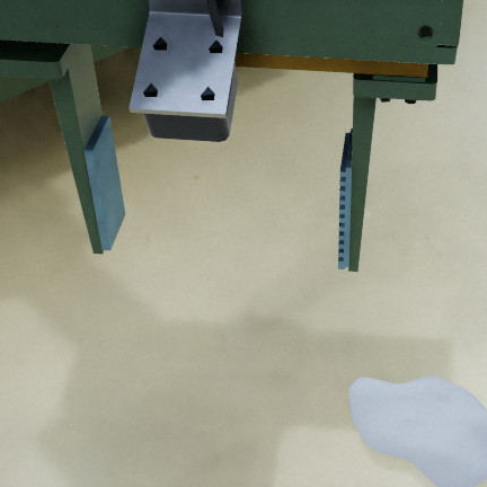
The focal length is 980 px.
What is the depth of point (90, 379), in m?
0.430
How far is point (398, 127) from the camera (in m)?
0.532
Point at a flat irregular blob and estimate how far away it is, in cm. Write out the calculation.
Pixel: (461, 435)
Edges: (404, 459), (448, 382)
Size in pixels = √((448 − 404)² + (459 − 382)²) = 89 px
Real size ≈ 3.7 cm
Depth = focal length × real size ÷ size in pixels = 980 × 3.7 ÷ 89 = 40.7 cm
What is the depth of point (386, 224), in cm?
48.7
